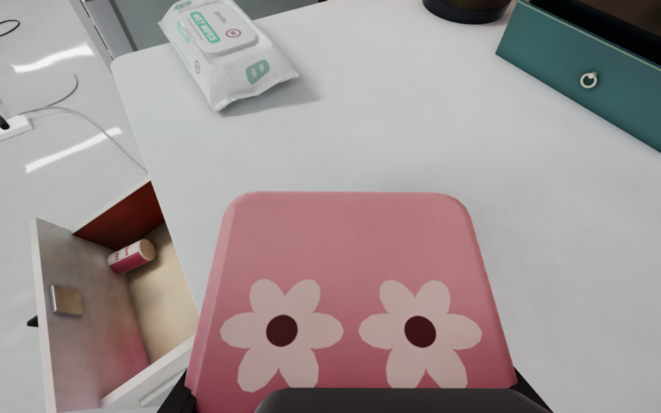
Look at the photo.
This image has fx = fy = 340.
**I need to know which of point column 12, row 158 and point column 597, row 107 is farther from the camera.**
point column 12, row 158

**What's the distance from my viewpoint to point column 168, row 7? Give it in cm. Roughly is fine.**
about 76 cm

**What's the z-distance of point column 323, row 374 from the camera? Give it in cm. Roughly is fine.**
about 8 cm

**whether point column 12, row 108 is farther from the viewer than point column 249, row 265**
yes

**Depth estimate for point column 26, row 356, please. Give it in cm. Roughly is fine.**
about 90 cm

